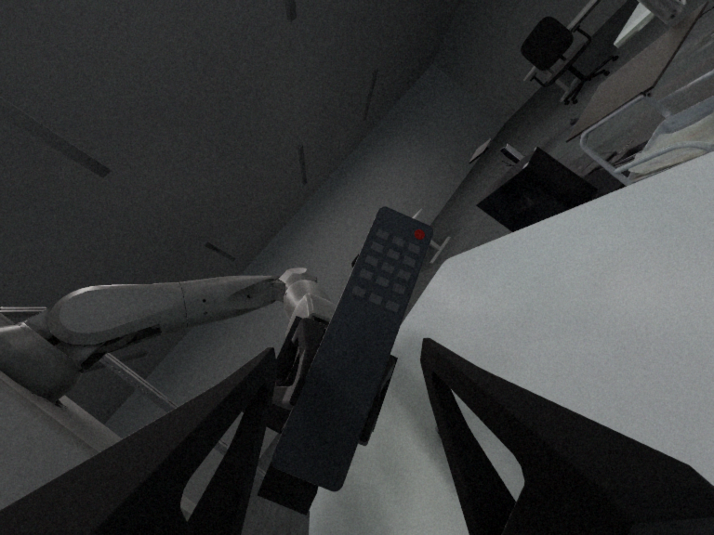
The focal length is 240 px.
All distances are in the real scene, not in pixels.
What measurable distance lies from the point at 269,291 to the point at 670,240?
0.73m

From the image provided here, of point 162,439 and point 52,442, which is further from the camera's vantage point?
point 52,442

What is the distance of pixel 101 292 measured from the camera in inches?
18.83

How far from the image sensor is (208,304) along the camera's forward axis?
1.892 feet

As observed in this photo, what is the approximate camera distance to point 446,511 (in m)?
0.26

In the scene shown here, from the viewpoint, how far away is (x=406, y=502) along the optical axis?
306mm

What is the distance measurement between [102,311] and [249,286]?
0.897 ft

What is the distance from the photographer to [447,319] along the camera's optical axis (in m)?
0.53

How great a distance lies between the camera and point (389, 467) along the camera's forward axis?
0.38 metres

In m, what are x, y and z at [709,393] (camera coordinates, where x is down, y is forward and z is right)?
(0.083, 0.160, 0.232)

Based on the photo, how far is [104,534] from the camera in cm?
3.5

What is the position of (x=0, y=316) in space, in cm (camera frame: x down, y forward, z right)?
(9.9, 49.6, -72.6)

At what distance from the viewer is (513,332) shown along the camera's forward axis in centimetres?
34.4

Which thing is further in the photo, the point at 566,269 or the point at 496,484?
the point at 566,269

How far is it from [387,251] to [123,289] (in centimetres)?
61.1

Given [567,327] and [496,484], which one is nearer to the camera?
[496,484]

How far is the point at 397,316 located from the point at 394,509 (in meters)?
0.33

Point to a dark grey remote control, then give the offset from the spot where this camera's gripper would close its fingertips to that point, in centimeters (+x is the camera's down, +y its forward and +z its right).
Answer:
[319, 439], offset (4.6, 1.0, -1.5)
